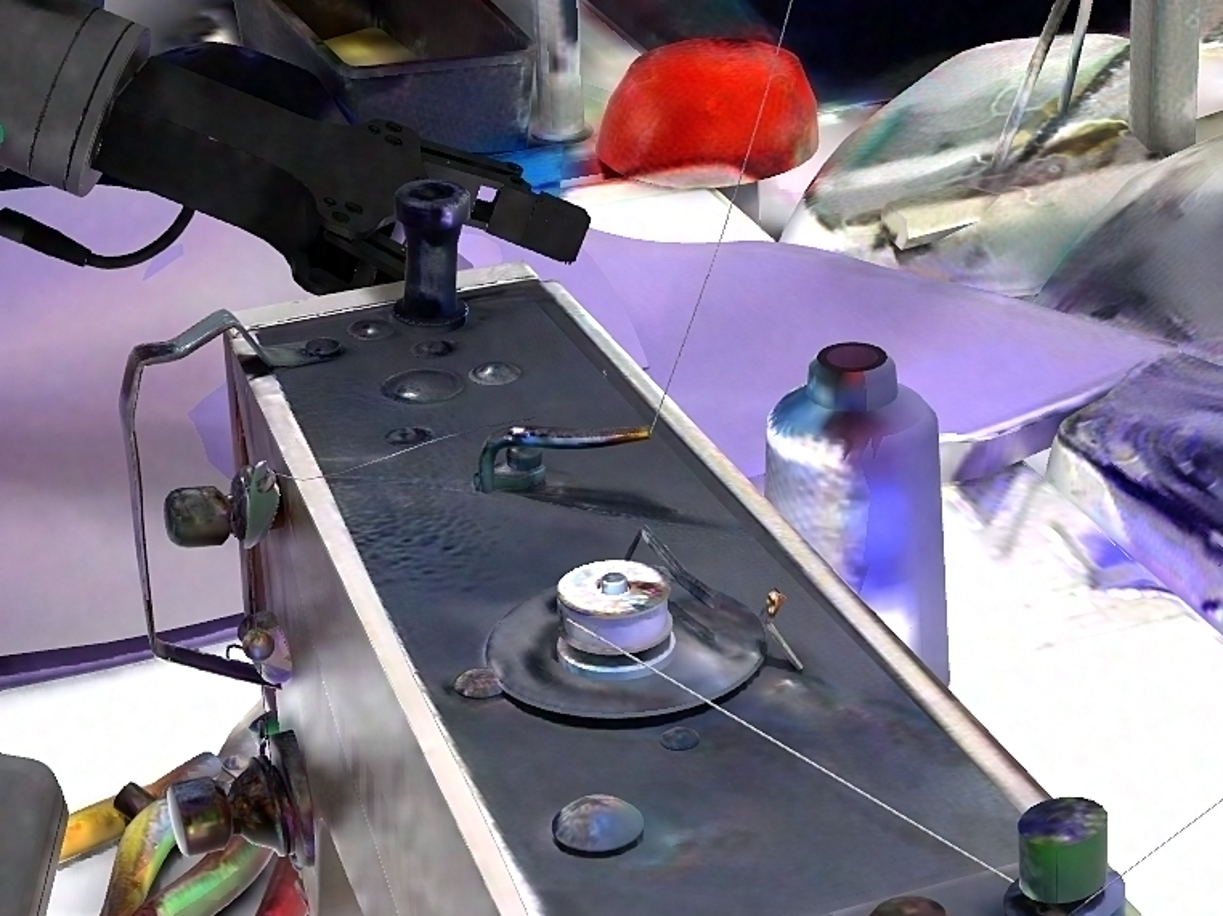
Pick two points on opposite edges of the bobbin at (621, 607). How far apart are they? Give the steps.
Real span ≈ 2.1 cm
Edges: (561, 607), (667, 607)
Span in the image = 667 - 561 = 106 px
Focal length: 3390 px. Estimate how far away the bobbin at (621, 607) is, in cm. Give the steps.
Depth = focal length * real span / span in the image = 3390 * 2.1 / 106 = 67.2 cm
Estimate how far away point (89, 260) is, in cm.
107.6
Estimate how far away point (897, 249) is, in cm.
149.6
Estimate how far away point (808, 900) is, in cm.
59.7
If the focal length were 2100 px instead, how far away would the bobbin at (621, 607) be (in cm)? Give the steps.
Depth = focal length * real span / span in the image = 2100 * 2.1 / 106 = 41.6 cm
